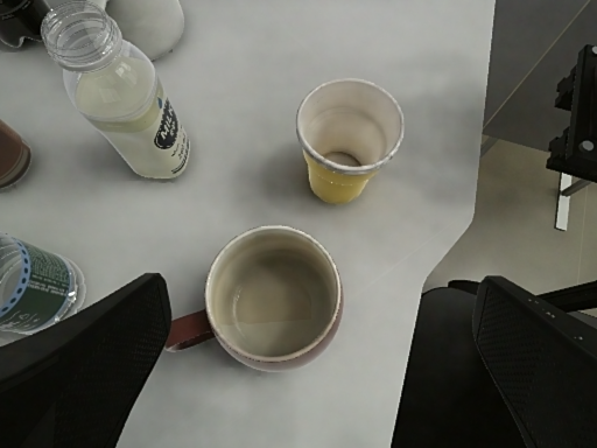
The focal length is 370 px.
fingertip proximity the red mug @ (295, 295) or the yellow cup @ (358, 132)	The red mug
the milk bottle @ (140, 131) L-R distance from jaws	Left: 12 cm
gripper-frame in-plane fingertip move to pixel (278, 421)	Left: 3 cm, down: 17 cm
